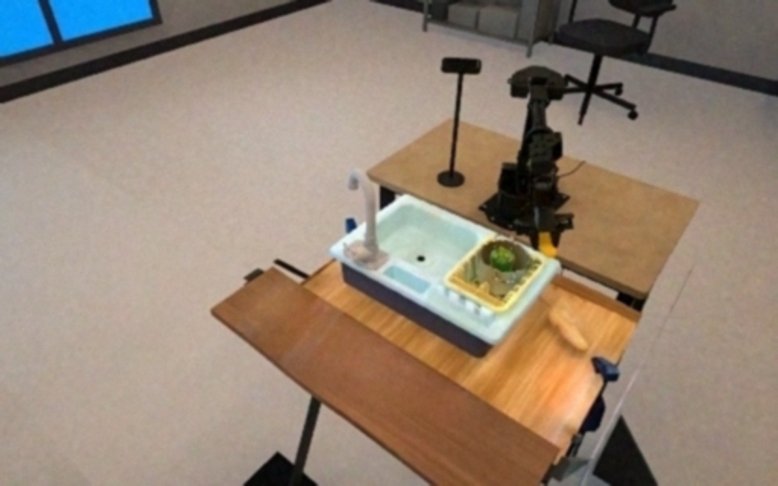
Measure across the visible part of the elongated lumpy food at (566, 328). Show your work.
Actual span ≈ 9.7 cm
Endpoints: (550, 312), (587, 350)
Span in the image = sqrt((587 - 550)^2 + (350 - 312)^2) = 53 px
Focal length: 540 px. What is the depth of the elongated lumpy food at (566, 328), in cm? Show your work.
Distance from the camera = focal length * actual span / span in the image = 540 * 9.7 / 53 = 98.8 cm
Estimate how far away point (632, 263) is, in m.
1.217
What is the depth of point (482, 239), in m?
1.110
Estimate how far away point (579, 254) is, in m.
1.239
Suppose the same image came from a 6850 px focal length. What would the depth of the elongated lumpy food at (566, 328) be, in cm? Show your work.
Distance from the camera = focal length * actual span / span in the image = 6850 * 9.7 / 53 = 1253.7 cm
